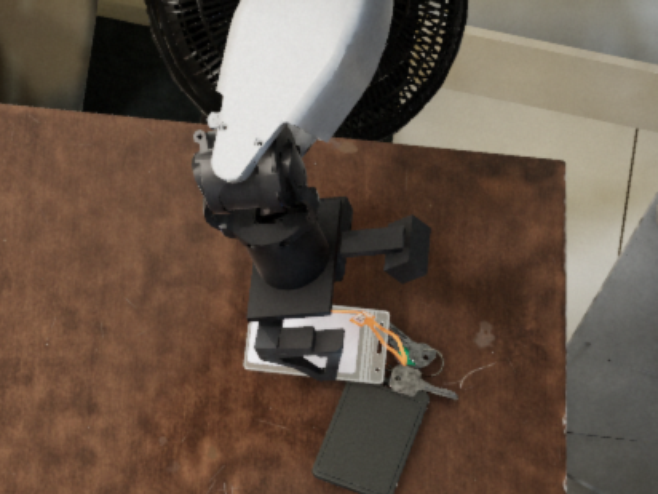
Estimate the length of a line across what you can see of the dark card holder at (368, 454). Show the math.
True span ≈ 6.6 cm
Edges: (337, 405), (410, 450)
Span in the image = √((410 − 337)² + (450 − 405)²) = 86 px
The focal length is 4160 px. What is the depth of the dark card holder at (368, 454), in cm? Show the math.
Distance from the camera = focal length × true span / span in the image = 4160 × 6.6 / 86 = 319.3 cm
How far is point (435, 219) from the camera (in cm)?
331.4
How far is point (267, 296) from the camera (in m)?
3.14
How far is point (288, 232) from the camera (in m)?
3.09
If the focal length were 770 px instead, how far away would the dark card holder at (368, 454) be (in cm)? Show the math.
Distance from the camera = focal length × true span / span in the image = 770 × 6.6 / 86 = 59.1 cm
